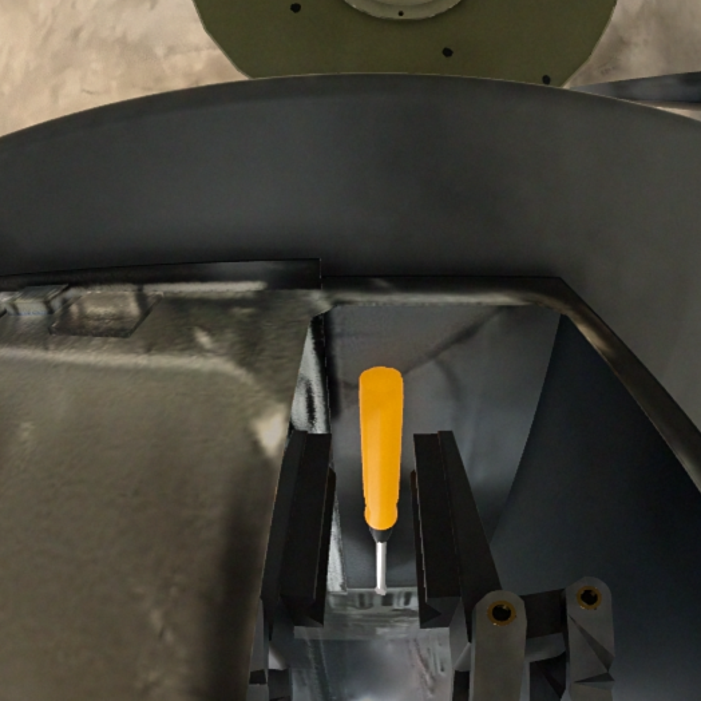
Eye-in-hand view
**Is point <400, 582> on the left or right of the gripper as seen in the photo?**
right

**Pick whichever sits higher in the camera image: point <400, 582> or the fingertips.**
the fingertips

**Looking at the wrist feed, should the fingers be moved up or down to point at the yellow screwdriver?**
down

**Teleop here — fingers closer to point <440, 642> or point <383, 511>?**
point <383, 511>

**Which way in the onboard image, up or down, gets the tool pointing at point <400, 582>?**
down

